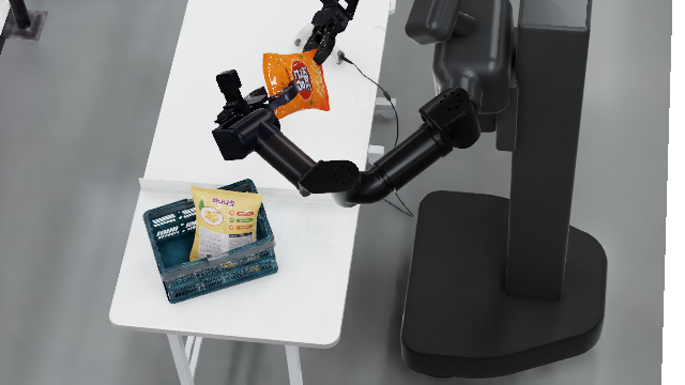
<question>Of the point at x=149, y=226 and the point at x=244, y=367, which sits deeper in the scene?</question>
<answer>the point at x=244, y=367</answer>
<question>How far back from the lens is the dark blue crate at x=192, y=282?</question>
<answer>around 3.83 m</answer>
<question>Now find how far the dark blue crate at x=192, y=282 is from the point at x=149, y=226.</question>
<answer>around 0.18 m</answer>
<question>I'd like the distance from the camera to the point at x=415, y=82.</question>
<answer>around 5.21 m</answer>
<question>Depth estimate for the point at x=567, y=276, please.</question>
<answer>around 4.43 m</answer>
